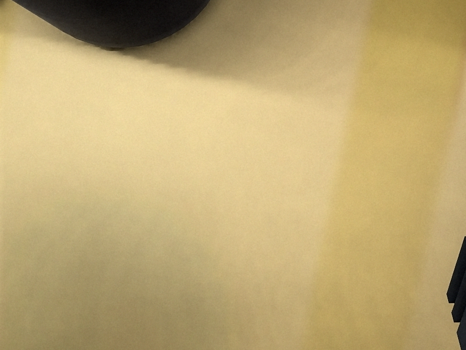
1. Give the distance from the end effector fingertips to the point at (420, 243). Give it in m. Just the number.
0.162
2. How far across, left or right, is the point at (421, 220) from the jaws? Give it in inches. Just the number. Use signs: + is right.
+2.8
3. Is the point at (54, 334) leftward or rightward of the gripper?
left
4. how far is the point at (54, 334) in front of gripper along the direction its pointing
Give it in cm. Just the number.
7.2
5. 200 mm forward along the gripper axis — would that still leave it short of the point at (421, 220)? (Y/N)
N.
